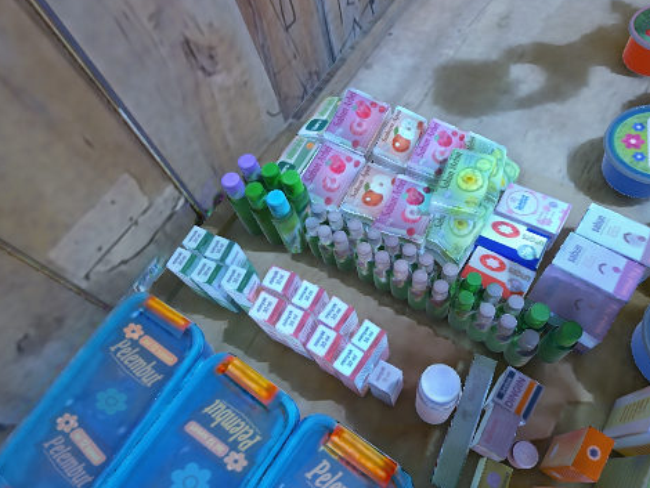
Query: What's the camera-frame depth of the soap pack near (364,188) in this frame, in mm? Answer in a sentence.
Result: The distance between the camera and the soap pack near (364,188) comes out to 597 mm.
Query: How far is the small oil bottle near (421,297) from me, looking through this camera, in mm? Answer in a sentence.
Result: Along the camera's viewing axis, the small oil bottle near (421,297) is 521 mm out.
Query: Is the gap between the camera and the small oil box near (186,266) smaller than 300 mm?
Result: No.
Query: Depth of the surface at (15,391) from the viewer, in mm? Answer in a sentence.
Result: The camera sees the surface at (15,391) at a depth of 565 mm.
